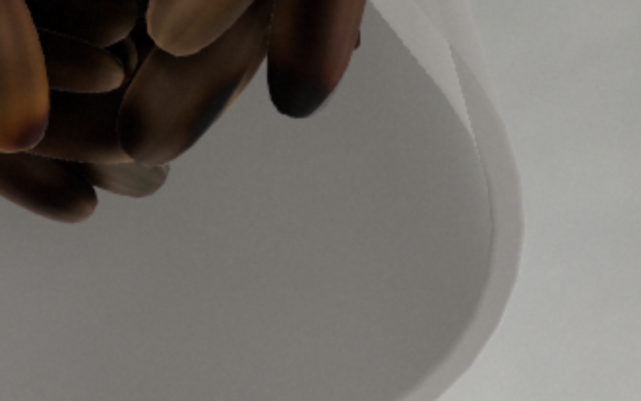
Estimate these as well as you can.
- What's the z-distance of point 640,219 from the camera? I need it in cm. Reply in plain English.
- It's about 17.0 cm away.
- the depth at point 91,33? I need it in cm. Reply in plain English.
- 13.6 cm.
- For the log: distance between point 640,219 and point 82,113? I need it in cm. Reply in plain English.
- Roughly 6.3 cm.
